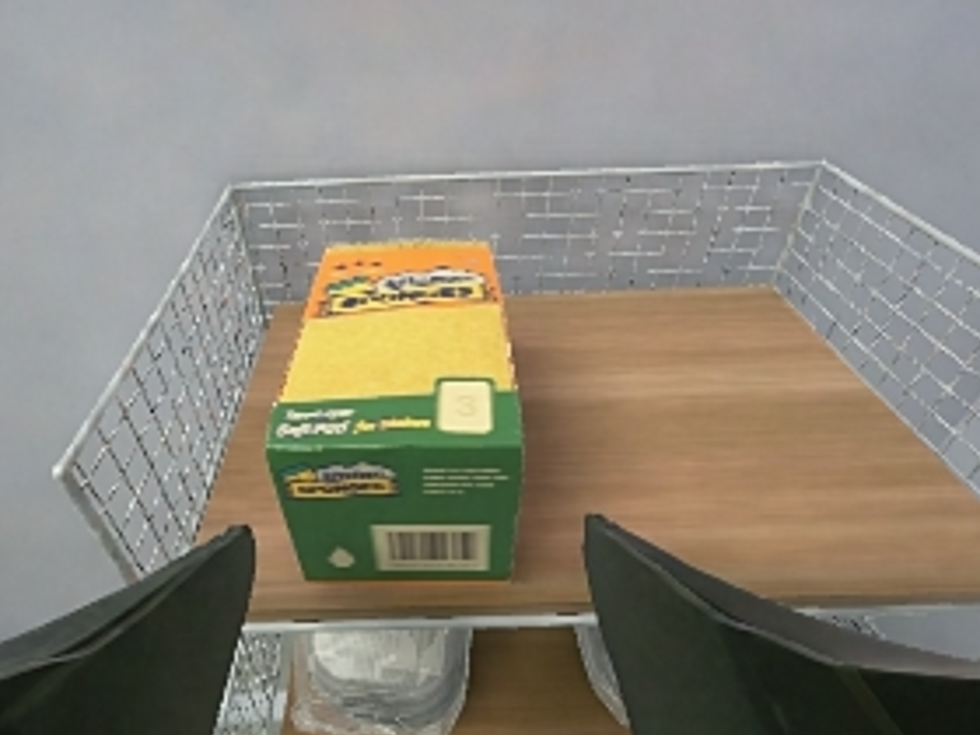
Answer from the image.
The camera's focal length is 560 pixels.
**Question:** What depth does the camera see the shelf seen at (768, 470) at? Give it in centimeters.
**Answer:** 22.1

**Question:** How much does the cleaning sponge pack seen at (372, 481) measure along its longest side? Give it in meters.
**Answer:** 0.132

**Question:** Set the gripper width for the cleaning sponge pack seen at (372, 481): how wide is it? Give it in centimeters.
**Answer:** 7.0

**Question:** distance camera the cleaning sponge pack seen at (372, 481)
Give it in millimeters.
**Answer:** 156

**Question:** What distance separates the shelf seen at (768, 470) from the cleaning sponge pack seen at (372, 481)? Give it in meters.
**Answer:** 0.163

